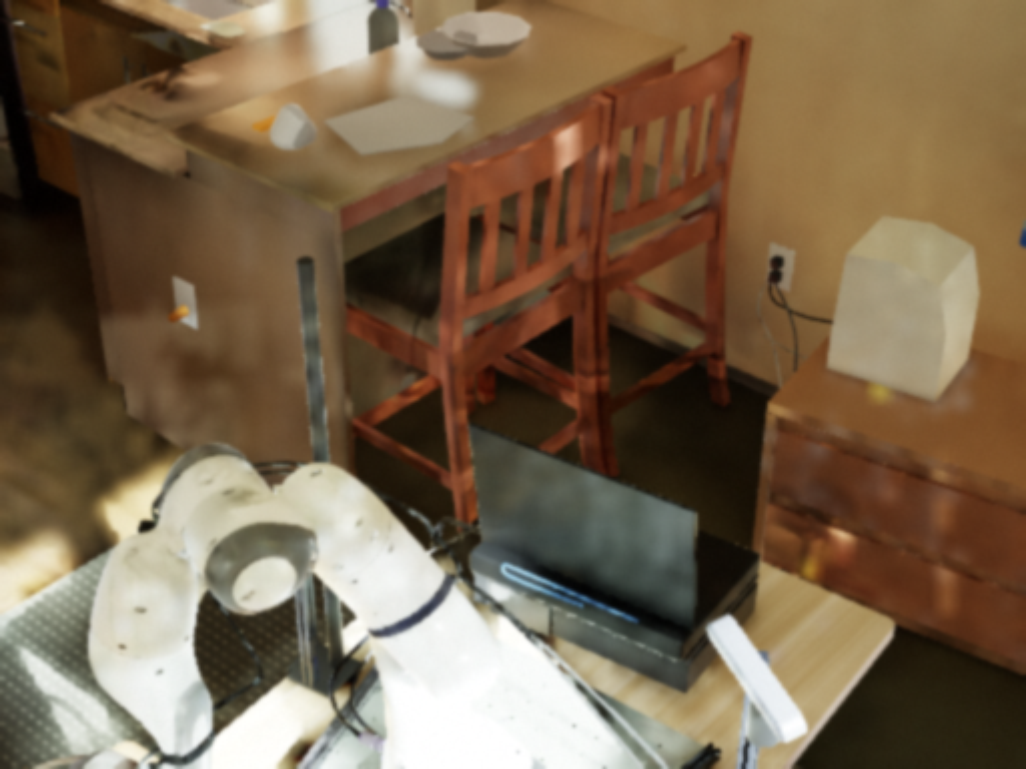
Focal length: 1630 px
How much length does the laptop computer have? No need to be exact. Approx. 0.4 metres
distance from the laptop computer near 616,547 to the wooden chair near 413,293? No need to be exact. Approx. 1.4 metres
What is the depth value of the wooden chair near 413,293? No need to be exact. Approx. 3.6 metres
